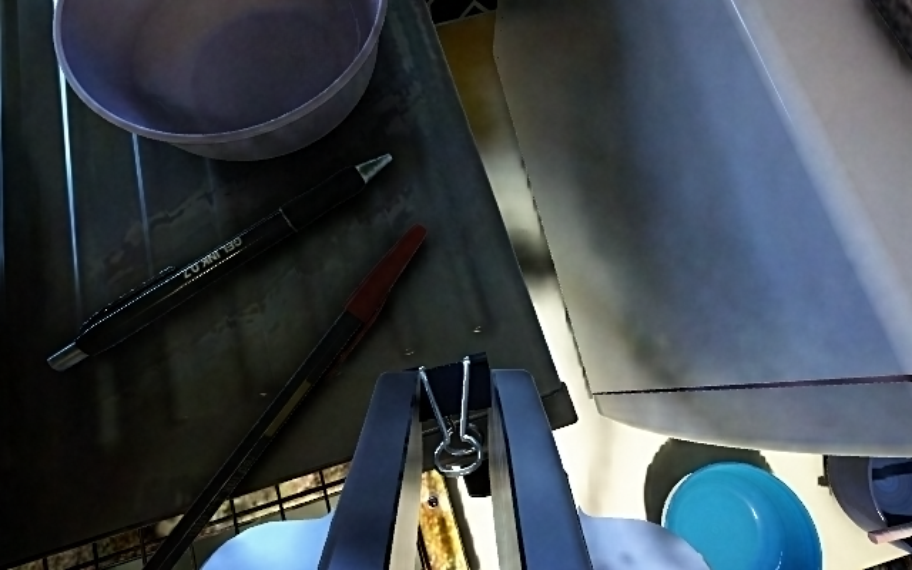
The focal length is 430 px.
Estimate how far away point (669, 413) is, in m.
0.243
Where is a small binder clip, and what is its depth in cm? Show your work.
Pixel: (439, 394)
Edge pixels: (444, 364), (469, 472)
Size in the image = √((469 - 444)² + (472 - 364)²) = 111 px
Real size ≈ 1.8 cm
Distance = focal length · real size / size in the image = 430 · 1.8 / 111 = 7.0 cm
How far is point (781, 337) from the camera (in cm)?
15.0
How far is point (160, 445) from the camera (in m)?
0.153
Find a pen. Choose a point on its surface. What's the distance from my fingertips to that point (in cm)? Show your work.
Where the fingertips would meet: pixel (459, 419), depth ≈ 7.5 cm
Pen: pixel (143, 308), depth ≈ 15.6 cm
Forward = object depth - fingertip depth = 15.6 - 7.5 = 8.1 cm
Right of the fingertips ≈ -11.4 cm
Down from the fingertips ≈ -1.5 cm
Distance = √(forward² + right² + down²) = √(8.1² + (-11.4)² + (-1.5)²) = 14.1 cm
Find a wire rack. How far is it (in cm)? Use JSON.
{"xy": [304, 493], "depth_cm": 25.1}
